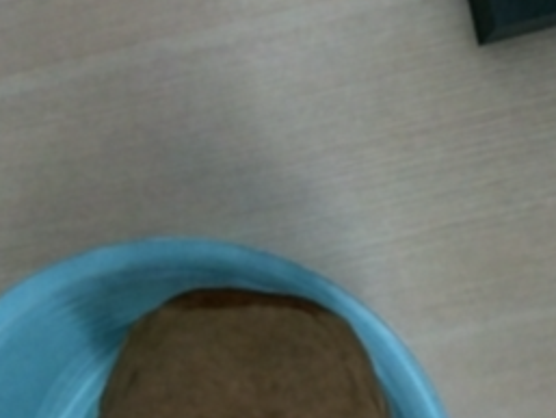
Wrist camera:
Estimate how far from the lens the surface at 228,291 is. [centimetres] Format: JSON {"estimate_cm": 23.6}
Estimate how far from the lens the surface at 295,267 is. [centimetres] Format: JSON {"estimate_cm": 29.4}
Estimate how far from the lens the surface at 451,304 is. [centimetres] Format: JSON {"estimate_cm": 38.4}
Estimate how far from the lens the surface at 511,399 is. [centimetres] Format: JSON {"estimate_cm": 37.9}
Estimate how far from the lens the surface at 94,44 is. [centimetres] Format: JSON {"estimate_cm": 39.2}
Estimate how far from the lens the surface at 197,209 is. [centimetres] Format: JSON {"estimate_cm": 38.4}
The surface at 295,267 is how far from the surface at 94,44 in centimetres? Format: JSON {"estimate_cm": 18.1}
